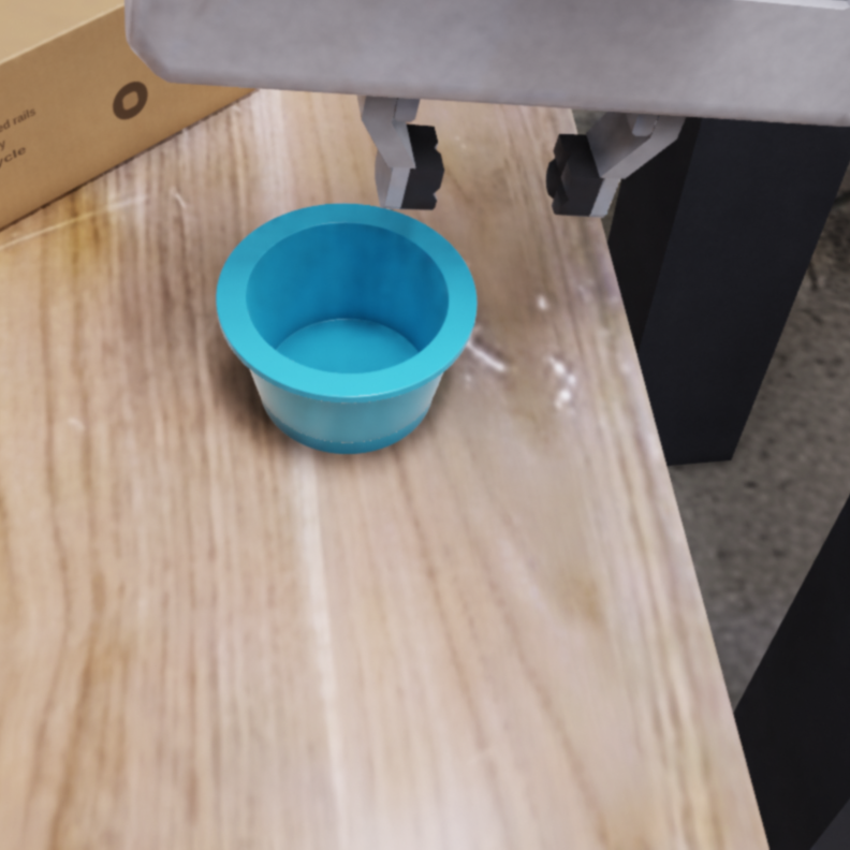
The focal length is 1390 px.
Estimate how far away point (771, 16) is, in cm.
34.0
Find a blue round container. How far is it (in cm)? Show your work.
Position in the image: (352, 326)
Opposite edges: (294, 210), (416, 427)
Size in the image = √((416 − 294)² + (427 − 210)²) = 249 px
Actual size ≈ 7.5 cm
Depth = focal length × actual size / size in the image = 1390 × 7.5 / 249 = 41.9 cm
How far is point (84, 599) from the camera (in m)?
0.383
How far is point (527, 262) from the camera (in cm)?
48.0
